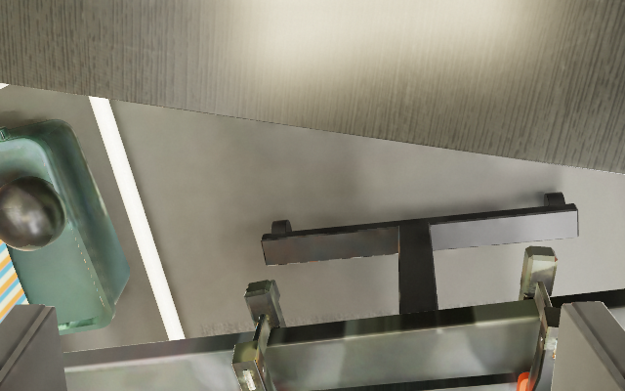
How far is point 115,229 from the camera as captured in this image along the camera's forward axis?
1.557 m

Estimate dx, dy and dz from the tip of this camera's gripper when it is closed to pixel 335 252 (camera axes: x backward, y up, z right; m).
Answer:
(-1.274, -0.090, 0.045)

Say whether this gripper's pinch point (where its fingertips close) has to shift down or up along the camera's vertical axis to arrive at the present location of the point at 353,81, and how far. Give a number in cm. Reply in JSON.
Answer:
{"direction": "up", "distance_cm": 8.3}

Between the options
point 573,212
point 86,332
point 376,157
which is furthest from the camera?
point 86,332

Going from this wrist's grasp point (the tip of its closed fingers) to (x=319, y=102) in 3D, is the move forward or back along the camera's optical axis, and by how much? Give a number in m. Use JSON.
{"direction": "forward", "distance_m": 0.262}

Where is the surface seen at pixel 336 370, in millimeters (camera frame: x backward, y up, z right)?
(-586, -142, 19)

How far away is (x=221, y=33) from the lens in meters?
0.390

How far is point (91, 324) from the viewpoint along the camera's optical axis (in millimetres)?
1477

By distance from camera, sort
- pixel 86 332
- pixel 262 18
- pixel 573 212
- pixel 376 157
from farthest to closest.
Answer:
pixel 86 332
pixel 376 157
pixel 573 212
pixel 262 18

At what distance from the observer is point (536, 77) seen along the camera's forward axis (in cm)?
38.2

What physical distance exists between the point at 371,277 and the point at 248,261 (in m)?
0.266

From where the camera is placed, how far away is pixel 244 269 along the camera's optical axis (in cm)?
156.5

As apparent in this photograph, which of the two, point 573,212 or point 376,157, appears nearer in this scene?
point 573,212

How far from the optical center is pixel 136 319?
5.410 feet

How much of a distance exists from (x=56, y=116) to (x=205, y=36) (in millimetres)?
1169

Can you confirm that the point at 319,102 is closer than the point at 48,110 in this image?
Yes

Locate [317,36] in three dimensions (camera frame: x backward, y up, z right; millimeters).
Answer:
(-385, 84, 3)

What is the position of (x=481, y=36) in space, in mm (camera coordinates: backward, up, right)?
(-377, 83, 88)

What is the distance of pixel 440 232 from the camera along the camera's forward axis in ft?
4.497

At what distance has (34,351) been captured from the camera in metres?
0.112

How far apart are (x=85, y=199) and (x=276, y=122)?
3.717ft

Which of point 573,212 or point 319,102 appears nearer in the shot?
point 319,102

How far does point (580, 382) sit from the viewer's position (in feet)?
0.371

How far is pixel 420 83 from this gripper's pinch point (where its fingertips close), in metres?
0.272

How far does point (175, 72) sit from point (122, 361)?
302 mm

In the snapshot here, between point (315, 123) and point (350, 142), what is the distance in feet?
3.348

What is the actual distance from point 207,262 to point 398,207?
1.417 ft
